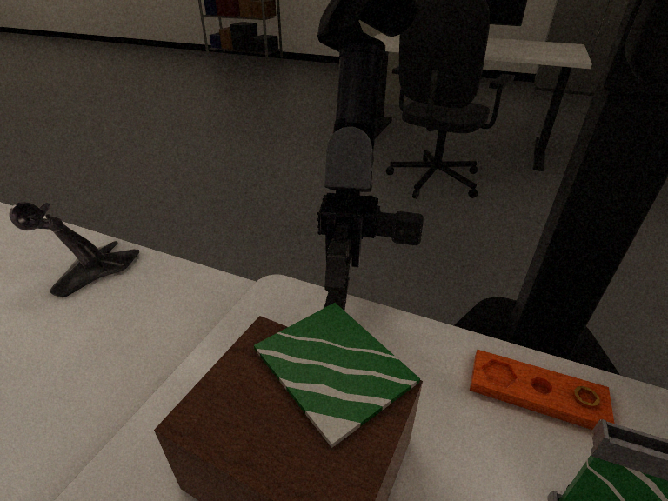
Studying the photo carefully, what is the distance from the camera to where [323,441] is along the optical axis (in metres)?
0.39

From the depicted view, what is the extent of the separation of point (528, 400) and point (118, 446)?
1.740 ft

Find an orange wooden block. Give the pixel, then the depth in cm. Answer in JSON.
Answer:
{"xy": [549, 384], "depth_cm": 57.1}

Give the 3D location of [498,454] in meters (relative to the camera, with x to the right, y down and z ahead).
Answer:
(0.203, 0.252, 0.507)

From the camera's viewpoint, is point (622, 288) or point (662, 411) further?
point (622, 288)

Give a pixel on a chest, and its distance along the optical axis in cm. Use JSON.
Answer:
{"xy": [257, 429], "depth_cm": 40.1}

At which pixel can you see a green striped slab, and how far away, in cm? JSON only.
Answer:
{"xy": [320, 383], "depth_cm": 43.6}

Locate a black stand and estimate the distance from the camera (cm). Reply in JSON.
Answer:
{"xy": [94, 257], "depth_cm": 82.4}

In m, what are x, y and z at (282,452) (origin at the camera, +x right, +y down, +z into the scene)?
(-0.048, 0.188, 0.382)

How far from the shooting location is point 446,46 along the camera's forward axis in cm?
209.9

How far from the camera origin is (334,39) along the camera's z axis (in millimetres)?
690

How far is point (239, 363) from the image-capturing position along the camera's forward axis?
46.6cm

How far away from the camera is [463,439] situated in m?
0.52

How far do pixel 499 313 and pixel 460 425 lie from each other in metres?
0.89

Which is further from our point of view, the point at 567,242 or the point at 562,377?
the point at 567,242

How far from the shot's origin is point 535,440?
52.2cm

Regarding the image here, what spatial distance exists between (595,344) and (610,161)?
69.4cm

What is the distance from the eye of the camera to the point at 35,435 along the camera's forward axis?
56.8 cm

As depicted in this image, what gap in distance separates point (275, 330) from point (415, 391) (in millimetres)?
181

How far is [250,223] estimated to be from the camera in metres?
2.35

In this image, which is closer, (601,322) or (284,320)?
(284,320)
